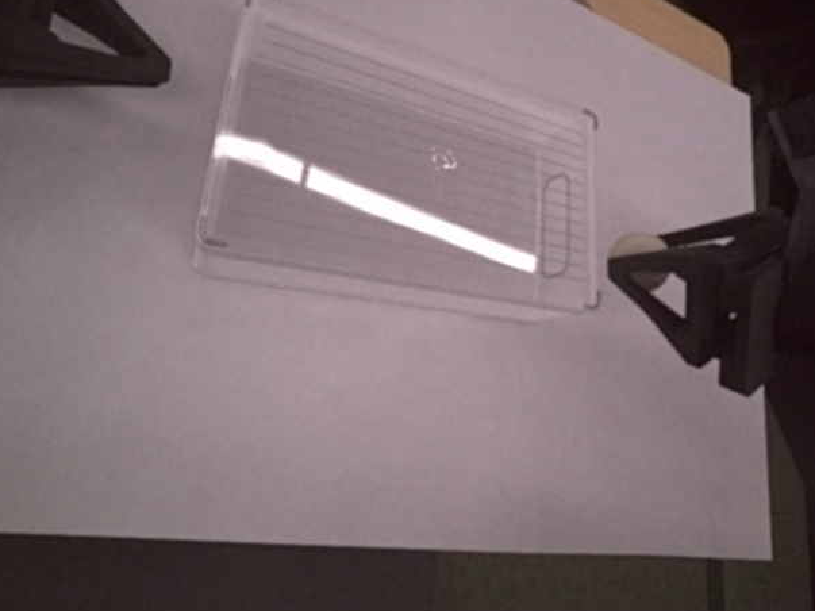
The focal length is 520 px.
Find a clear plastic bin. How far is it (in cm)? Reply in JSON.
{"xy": [406, 185], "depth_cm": 30.7}
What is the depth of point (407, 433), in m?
0.354
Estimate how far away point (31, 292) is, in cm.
27.9
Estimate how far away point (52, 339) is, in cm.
27.8
